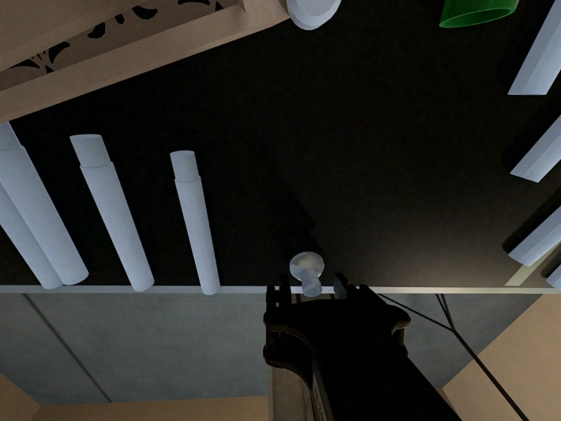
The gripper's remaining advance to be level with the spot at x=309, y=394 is 77mm.
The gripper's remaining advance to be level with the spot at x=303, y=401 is 73mm.
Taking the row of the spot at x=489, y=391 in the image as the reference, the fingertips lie above it.
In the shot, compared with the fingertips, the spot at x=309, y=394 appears lower.
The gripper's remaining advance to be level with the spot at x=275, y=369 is 111mm.
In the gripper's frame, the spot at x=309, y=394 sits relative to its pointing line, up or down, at 204mm down.
